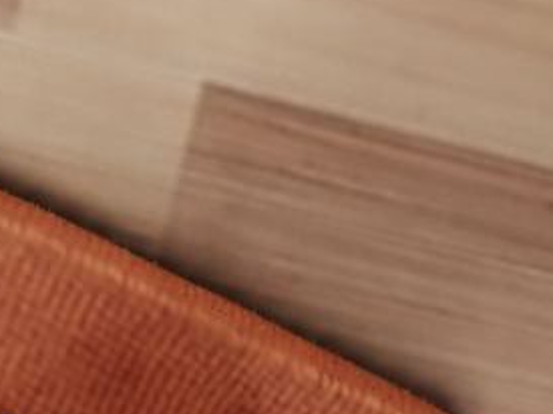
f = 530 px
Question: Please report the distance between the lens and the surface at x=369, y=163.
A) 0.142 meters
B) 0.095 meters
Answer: B

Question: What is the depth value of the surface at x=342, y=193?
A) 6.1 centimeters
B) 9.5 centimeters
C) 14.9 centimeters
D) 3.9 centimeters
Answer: B

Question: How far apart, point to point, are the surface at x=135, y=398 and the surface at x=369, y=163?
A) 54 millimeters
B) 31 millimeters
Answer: A

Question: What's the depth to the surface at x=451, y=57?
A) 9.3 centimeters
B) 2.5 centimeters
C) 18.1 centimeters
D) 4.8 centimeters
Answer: A

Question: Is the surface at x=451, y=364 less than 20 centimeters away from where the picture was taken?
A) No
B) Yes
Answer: B

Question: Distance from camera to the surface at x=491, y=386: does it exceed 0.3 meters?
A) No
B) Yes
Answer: A

